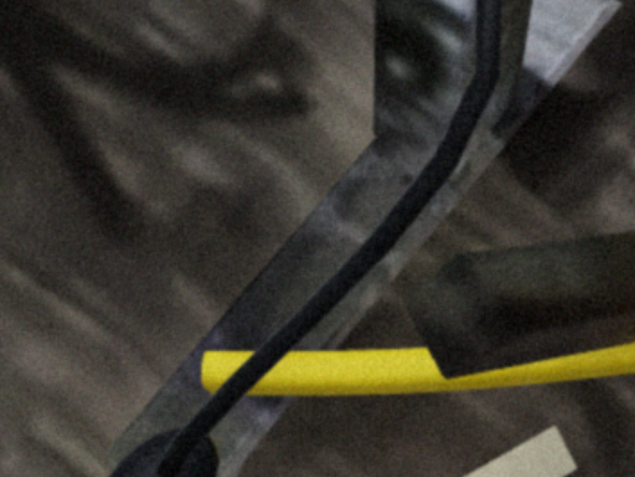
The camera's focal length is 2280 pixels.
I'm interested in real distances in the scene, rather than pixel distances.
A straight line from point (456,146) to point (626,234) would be eight centimetres long.
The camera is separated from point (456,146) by forty-four centimetres.
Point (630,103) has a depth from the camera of one hundred forty-six centimetres.
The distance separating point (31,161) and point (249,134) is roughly fourteen centimetres.
